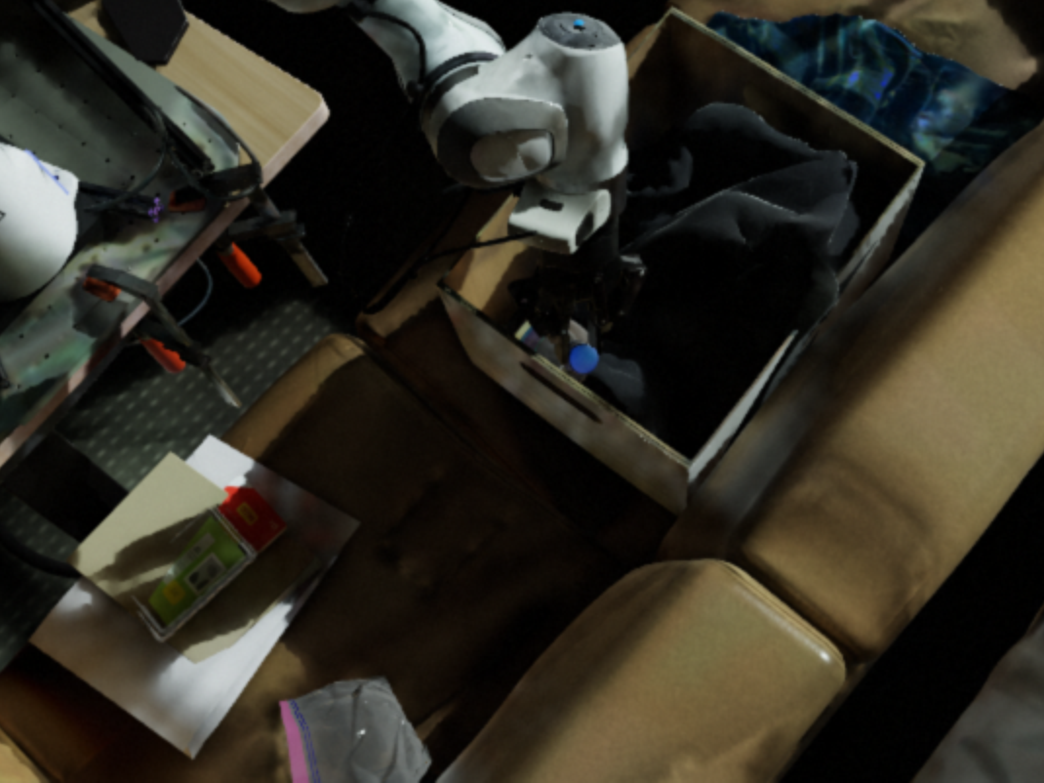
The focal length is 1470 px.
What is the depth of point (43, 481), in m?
1.605
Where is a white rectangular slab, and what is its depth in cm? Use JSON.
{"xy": [123, 651], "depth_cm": 155.4}
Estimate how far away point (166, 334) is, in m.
1.552
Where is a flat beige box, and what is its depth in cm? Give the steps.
Location: (118, 563)
Edge pixels: (111, 599), (208, 478)
Apparent span = sqrt((208 - 111)**2 + (599 - 478)**2) = 155 px
True span ~ 16.3 cm
Distance = focal length * true span / apparent span = 1470 * 16.3 / 155 = 154.6 cm
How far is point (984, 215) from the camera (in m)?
1.312
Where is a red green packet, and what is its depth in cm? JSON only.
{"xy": [246, 516], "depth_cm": 160.5}
